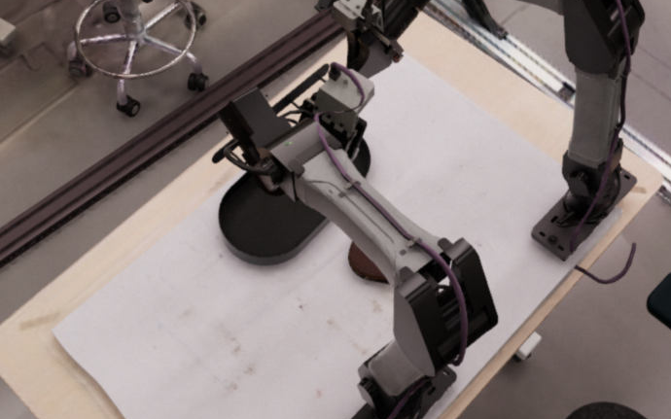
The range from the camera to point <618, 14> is 114 cm.
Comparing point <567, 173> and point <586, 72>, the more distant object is point <567, 173>.
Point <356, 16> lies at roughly 122 cm from the camera.
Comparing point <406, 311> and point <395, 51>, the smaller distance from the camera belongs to point <406, 311>.
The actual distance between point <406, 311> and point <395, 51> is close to 55 cm.
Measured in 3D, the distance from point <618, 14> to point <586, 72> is 8 cm.
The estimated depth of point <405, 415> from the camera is 122 cm.
